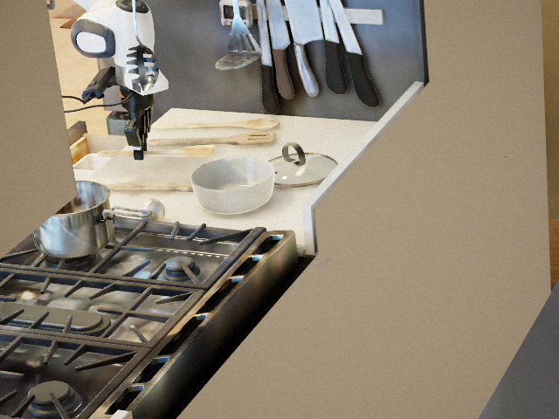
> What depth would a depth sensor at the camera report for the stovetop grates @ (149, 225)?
341 centimetres
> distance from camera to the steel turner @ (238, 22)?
316 centimetres
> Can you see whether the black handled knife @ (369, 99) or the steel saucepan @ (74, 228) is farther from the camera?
the black handled knife
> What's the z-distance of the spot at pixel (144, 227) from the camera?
341 centimetres
